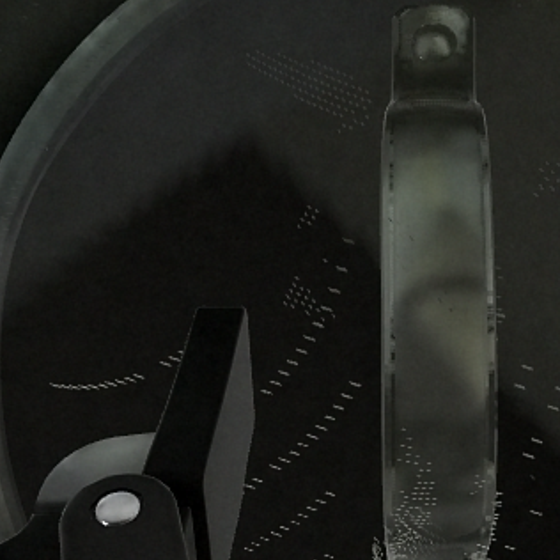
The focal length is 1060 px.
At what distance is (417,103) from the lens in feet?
0.537

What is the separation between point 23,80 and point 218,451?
0.108 metres

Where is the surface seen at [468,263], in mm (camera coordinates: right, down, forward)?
(26, -2, 147)

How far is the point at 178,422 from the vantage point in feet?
0.420

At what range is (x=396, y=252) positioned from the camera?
148mm

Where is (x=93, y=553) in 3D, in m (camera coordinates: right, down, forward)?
(-0.018, 0.026, 0.107)

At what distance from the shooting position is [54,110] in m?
0.200

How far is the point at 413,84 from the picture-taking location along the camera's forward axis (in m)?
0.184

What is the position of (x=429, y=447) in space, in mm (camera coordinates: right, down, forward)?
(20, 23, 146)

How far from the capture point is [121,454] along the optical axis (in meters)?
0.128

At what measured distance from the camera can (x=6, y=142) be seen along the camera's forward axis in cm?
21.3

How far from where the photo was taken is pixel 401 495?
0.148 meters

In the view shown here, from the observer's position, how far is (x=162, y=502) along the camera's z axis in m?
0.112
